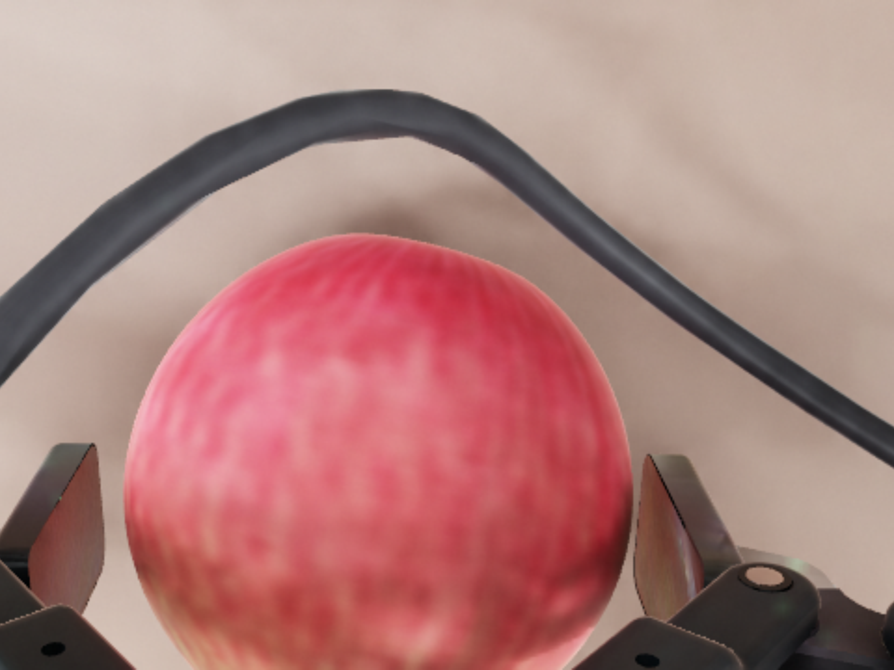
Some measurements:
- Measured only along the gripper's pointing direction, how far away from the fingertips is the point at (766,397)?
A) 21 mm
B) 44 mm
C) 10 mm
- A)
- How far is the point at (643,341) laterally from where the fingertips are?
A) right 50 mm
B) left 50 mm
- A)
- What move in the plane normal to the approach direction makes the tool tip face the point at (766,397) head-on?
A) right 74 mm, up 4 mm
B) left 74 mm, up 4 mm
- A)
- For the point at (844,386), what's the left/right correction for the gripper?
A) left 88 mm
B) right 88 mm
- B)
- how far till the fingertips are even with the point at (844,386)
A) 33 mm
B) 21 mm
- B)
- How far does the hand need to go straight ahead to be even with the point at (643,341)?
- 22 mm
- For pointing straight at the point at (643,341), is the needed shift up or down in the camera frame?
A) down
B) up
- B)
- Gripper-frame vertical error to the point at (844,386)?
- up 6 mm
